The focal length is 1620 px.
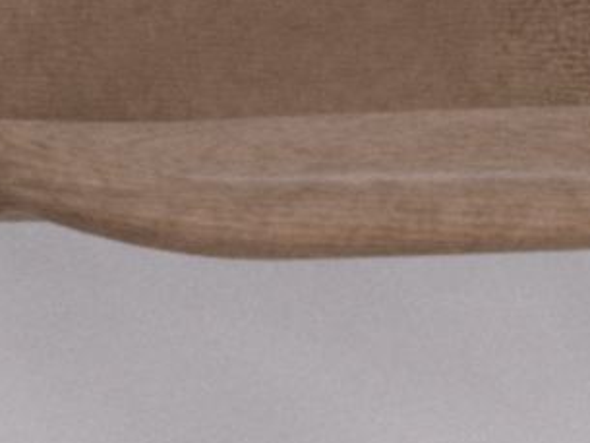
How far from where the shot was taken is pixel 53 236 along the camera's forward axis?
434 mm

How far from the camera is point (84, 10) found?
41.8 centimetres

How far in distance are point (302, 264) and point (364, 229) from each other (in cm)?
22.3

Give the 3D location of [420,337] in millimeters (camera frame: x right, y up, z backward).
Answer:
(36, -33, -461)

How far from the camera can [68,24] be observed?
0.417 metres

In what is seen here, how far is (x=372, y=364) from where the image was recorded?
1.503 ft

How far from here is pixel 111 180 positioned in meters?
0.221

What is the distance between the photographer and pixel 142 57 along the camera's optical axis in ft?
1.382

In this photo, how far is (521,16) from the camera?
44.5 cm

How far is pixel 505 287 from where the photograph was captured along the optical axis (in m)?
0.467

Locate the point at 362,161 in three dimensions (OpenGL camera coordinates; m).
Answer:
(0.012, 0.010, -0.276)

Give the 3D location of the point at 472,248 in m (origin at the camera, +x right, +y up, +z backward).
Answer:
(0.026, -0.004, -0.236)

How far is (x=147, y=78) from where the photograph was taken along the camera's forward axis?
0.421 metres

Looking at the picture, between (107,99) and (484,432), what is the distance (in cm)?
14.7
